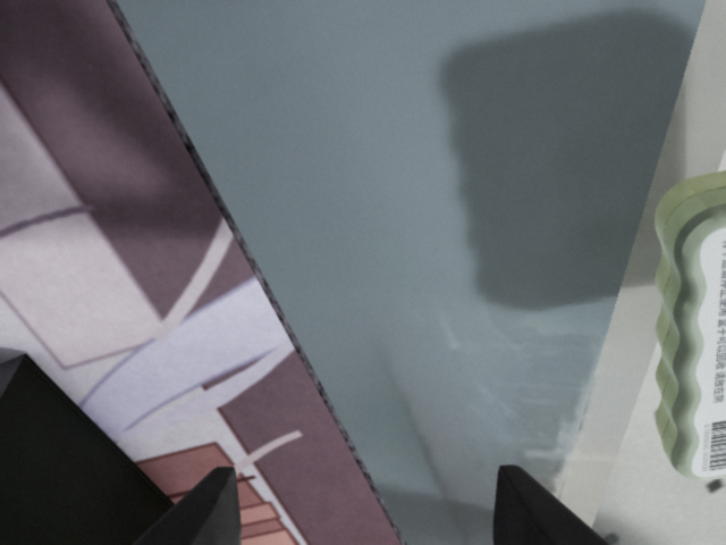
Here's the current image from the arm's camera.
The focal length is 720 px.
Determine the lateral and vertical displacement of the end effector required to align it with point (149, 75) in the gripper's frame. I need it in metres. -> left by 0.040 and up by 0.054
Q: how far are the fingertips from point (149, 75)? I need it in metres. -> 0.086
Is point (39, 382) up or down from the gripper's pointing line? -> down
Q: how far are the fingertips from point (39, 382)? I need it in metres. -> 0.102
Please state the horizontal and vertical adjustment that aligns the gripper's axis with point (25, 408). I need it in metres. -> left by 0.078 and down by 0.021
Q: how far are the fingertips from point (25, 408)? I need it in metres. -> 0.097
